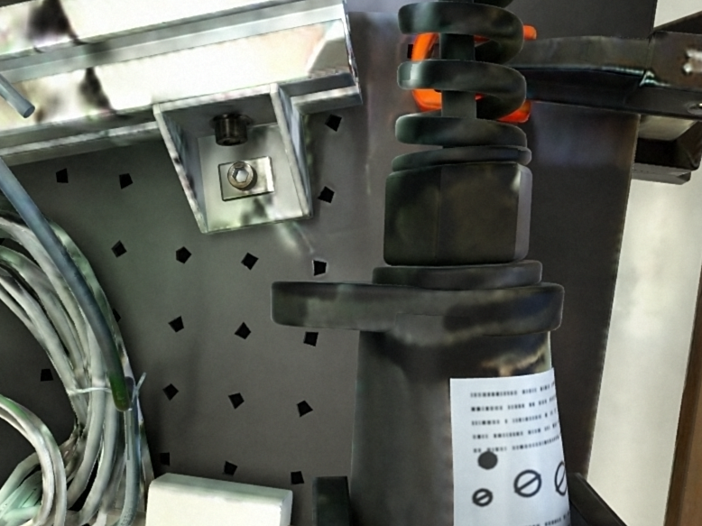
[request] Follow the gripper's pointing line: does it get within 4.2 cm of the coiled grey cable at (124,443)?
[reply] no
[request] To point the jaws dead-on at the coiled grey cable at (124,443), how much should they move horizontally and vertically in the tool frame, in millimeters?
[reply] left 95, down 24
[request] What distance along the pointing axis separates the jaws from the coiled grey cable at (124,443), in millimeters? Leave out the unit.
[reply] 107
